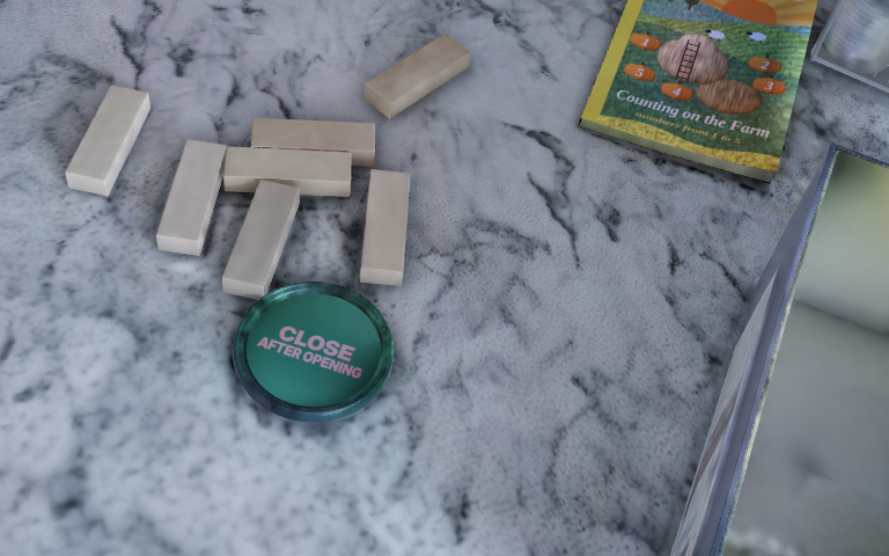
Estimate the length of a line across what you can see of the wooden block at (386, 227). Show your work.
Physical size ≈ 2.4 cm
Edge pixels: (364, 225), (406, 229)
Size in the image = sqrt((406 - 364)^2 + (229 - 225)^2) = 42 px
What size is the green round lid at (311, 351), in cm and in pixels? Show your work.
Physical size ≈ 8.6 cm
Edge pixels: (232, 351), (393, 351)
Size in the image = 393 - 232 = 161 px
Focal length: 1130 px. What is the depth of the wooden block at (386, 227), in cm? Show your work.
Depth = focal length * physical size / size in the image = 1130 * 2.4 / 42 = 64.6 cm
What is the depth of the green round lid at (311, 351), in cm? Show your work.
Depth = focal length * physical size / size in the image = 1130 * 8.6 / 161 = 60.4 cm
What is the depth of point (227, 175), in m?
0.67
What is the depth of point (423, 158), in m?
0.71
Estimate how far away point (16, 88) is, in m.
0.71
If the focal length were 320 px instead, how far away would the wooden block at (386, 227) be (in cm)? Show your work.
Depth = focal length * physical size / size in the image = 320 * 2.4 / 42 = 18.3 cm
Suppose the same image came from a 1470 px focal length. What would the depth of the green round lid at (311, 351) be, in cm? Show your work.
Depth = focal length * physical size / size in the image = 1470 * 8.6 / 161 = 78.5 cm
